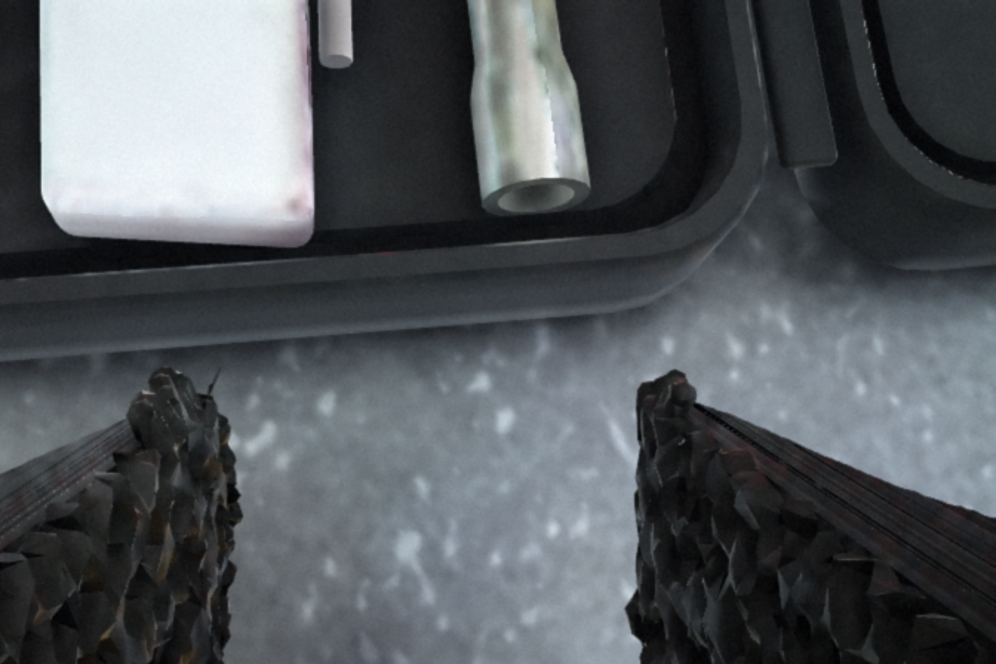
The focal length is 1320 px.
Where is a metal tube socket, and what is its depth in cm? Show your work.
Position in the image: (518, 60)
Edges: (471, 110), (577, 98)
Span in the image = sqrt((577 - 471)**2 + (110 - 98)**2) = 107 px
Actual span ~ 1.5 cm
Depth = focal length * actual span / span in the image = 1320 * 1.5 / 107 = 18.5 cm
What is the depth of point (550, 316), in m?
0.203
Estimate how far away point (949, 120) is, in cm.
19.6
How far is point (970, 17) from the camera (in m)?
0.201
